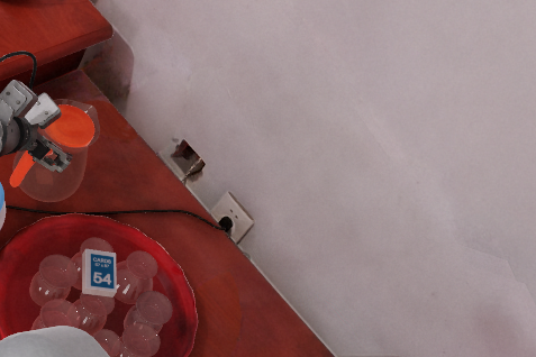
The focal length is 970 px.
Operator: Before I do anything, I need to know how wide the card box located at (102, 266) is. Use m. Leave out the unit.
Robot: 0.06
